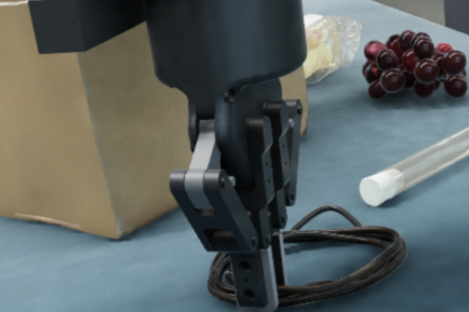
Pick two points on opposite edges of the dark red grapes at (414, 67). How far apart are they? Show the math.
Real size ≈ 5.1 cm
Opposite edges: (414, 32), (415, 93)
Size in pixels = √((415 − 414)² + (93 − 32)²) = 61 px
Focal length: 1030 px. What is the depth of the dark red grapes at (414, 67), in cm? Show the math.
Distance from the camera = focal length × real size / size in pixels = 1030 × 5.1 / 61 = 86.1 cm
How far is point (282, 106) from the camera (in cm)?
51.3
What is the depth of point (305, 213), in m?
0.67
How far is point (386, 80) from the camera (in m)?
0.86
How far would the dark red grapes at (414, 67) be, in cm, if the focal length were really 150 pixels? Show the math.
Distance from the camera = focal length × real size / size in pixels = 150 × 5.1 / 61 = 12.5 cm
